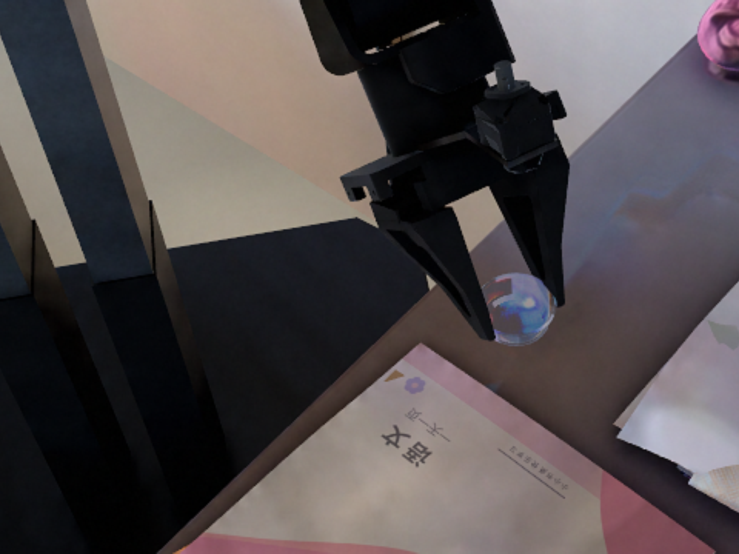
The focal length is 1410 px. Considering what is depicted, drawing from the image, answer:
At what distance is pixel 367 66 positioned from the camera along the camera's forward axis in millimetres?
664

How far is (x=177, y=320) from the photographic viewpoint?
3.847 ft

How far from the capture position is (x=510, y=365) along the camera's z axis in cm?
81.5

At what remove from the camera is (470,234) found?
5.750 ft

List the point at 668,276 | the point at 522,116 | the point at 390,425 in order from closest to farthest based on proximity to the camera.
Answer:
the point at 522,116 < the point at 390,425 < the point at 668,276

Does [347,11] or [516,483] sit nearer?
[347,11]

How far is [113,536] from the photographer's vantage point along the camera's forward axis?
1.344m

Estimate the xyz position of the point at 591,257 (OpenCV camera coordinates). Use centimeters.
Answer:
(13.6, -1.2, 86.1)

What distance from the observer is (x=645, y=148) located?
0.915 metres

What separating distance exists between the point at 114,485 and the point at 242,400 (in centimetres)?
18.2

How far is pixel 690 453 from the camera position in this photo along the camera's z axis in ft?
2.439

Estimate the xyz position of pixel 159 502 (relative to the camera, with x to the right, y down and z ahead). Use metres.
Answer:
(-0.202, 0.217, 1.363)

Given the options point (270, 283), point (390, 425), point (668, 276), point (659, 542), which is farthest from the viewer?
point (270, 283)

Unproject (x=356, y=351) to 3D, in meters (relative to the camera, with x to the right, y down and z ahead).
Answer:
(-0.013, 0.077, 1.457)

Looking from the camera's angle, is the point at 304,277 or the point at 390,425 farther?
the point at 304,277

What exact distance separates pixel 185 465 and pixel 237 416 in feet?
0.456

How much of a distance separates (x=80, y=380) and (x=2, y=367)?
85 millimetres

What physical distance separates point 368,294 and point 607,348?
2.297 feet

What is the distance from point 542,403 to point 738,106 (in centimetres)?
27.1

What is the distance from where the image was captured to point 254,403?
4.680 ft

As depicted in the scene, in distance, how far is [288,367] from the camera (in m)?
1.452

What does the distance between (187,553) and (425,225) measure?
0.226m
